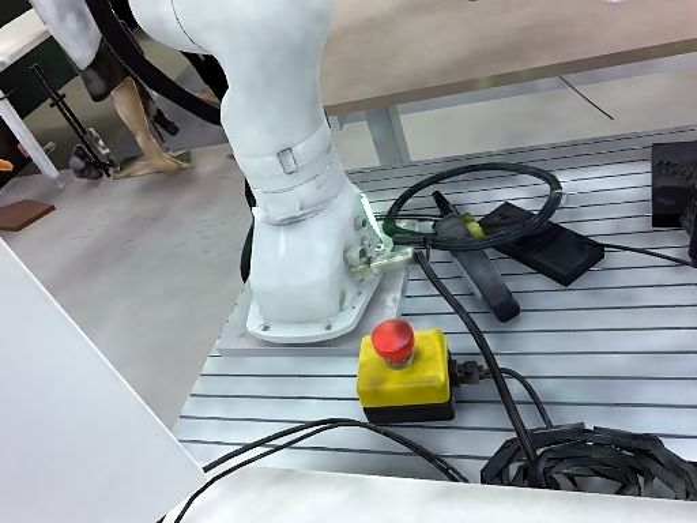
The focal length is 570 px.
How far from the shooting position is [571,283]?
0.638 m

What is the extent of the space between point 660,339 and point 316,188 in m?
0.383

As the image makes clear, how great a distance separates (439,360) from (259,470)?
0.619 ft

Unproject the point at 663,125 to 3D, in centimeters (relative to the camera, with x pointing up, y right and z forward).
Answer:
(48.5, 112.8, 204.2)

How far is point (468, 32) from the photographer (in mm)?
873

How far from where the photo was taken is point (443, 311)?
665 mm

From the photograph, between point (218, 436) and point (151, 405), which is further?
point (151, 405)

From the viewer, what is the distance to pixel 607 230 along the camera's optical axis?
68.6cm

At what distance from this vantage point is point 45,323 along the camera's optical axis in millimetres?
260

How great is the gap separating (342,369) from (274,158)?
24.4cm

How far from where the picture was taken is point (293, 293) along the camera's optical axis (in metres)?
0.632

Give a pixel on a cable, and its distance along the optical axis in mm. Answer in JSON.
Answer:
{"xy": [323, 421], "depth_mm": 497}

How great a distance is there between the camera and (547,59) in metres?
0.731

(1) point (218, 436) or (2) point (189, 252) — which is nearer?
(1) point (218, 436)

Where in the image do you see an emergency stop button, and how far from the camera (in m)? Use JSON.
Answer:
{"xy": [418, 383], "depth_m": 0.520}

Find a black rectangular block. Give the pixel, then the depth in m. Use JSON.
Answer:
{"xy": [557, 255], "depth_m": 0.651}

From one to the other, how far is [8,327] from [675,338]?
555 mm

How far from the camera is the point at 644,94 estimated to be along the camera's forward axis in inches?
87.58

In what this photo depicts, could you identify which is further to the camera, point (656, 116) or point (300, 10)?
point (656, 116)

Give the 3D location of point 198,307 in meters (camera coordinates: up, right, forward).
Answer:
(-0.165, -0.544, 2.062)
